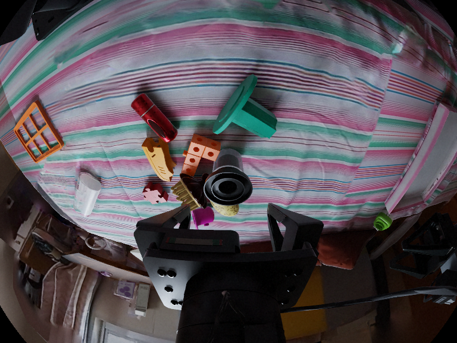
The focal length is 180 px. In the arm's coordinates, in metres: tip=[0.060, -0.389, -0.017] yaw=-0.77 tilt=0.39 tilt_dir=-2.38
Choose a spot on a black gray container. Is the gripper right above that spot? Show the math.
Black gray container: pixel (229, 170)
Where the gripper would land: (230, 168)
Error right in the picture ≈ 0.000 m
Error up in the picture ≈ 0.021 m
Picture right, in the arm's axes = (cos(yaw), sin(yaw)) = (cos(-0.77), sin(-0.77)) = (0.718, -0.696)
Picture up, in the arm's axes = (-sin(yaw), cos(yaw)) = (0.696, 0.718)
Move = error right * picture right + error up * picture up = 0.000 * (0.718, -0.696) + 0.021 * (0.696, 0.718) = (0.015, 0.015) m
Target = tip + move = (0.060, -0.389) + (0.015, 0.015) = (0.075, -0.374) m
Distance to move = sqrt(0.015^2 + 0.015^2) = 0.021 m
Lined up (within 0.02 m)? 0.021 >= 0.02, so no
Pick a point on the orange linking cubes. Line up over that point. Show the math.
Orange linking cubes: pixel (191, 160)
Where the gripper would land: (230, 168)
Error right in the picture ≈ -0.055 m
Error up in the picture ≈ -0.002 m
Picture right, in the arm's axes = (cos(yaw), sin(yaw)) = (cos(-0.77), sin(-0.77)) = (0.718, -0.696)
Picture up, in the arm's axes = (-sin(yaw), cos(yaw)) = (0.696, 0.718)
Move = error right * picture right + error up * picture up = -0.055 * (0.718, -0.696) + (-0.002) * (0.696, 0.718) = (-0.041, 0.037) m
Target = tip + move = (0.060, -0.389) + (-0.041, 0.037) = (0.019, -0.352) m
Distance to move = sqrt((-0.041)^2 + 0.037^2) = 0.055 m
Lined up before the move (within 0.02 m)? 0.055 >= 0.02, so no
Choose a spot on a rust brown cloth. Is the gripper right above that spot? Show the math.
Rust brown cloth: pixel (348, 242)
Where the gripper would land: (230, 168)
Error right in the picture ≈ 0.337 m
Error up in the picture ≈ -0.265 m
Picture right, in the arm's axes = (cos(yaw), sin(yaw)) = (cos(-0.77), sin(-0.77)) = (0.718, -0.696)
Picture up, in the arm's axes = (-sin(yaw), cos(yaw)) = (0.696, 0.718)
Move = error right * picture right + error up * picture up = 0.337 * (0.718, -0.696) + (-0.265) * (0.696, 0.718) = (0.058, -0.425) m
Target = tip + move = (0.060, -0.389) + (0.058, -0.425) = (0.118, -0.814) m
Distance to move = sqrt(0.058^2 + (-0.425)^2) = 0.429 m
Lined up (within 0.02 m)? 0.429 >= 0.02, so no
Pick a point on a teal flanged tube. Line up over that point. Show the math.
Teal flanged tube: pixel (240, 106)
Where the gripper would land: (230, 168)
Error right in the picture ≈ 0.009 m
Error up in the picture ≈ 0.091 m
Picture right, in the arm's axes = (cos(yaw), sin(yaw)) = (cos(-0.77), sin(-0.77)) = (0.718, -0.696)
Picture up, in the arm's axes = (-sin(yaw), cos(yaw)) = (0.696, 0.718)
Move = error right * picture right + error up * picture up = 0.009 * (0.718, -0.696) + 0.091 * (0.696, 0.718) = (0.070, 0.059) m
Target = tip + move = (0.060, -0.389) + (0.070, 0.059) = (0.130, -0.330) m
Distance to move = sqrt(0.070^2 + 0.059^2) = 0.092 m
Lined up before the move (within 0.02 m)? 0.092 >= 0.02, so no
